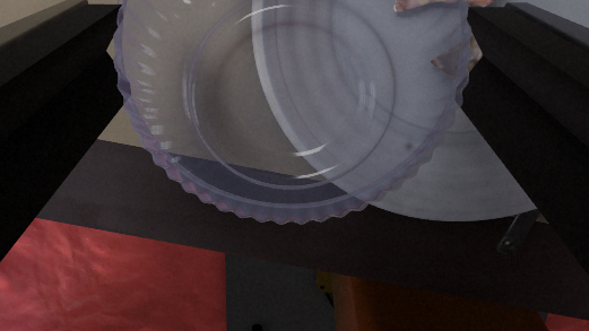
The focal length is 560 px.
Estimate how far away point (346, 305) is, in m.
0.559
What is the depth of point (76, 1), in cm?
11.5
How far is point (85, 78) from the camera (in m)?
0.108
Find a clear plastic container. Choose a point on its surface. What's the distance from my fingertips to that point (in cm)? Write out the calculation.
Where the fingertips would meet: pixel (291, 42), depth: about 12.8 cm
Clear plastic container: pixel (360, 81), depth: about 10.1 cm
Ahead = object depth - fingertip depth = 10.1 - 12.8 = -2.7 cm
Right of the fingertips: about 1.1 cm
Down from the fingertips: about 1.2 cm
Total distance = sqrt(ahead^2 + right^2 + down^2) = sqrt((-2.7)^2 + 1.1^2 + 1.2^2) = 3.2 cm
